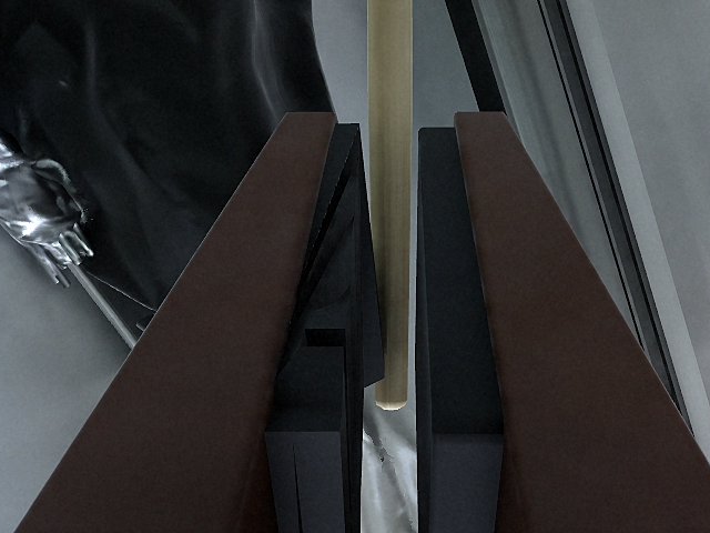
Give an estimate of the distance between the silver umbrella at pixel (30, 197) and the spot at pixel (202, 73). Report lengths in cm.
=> Somewhere around 12.5 cm.
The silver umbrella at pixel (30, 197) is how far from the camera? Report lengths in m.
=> That's 0.422 m.
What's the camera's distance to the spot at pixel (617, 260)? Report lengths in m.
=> Depth: 1.466 m.
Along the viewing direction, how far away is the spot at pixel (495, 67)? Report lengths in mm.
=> About 873 mm.
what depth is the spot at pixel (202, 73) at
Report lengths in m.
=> 0.402 m or so.
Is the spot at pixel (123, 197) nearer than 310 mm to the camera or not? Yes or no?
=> No.
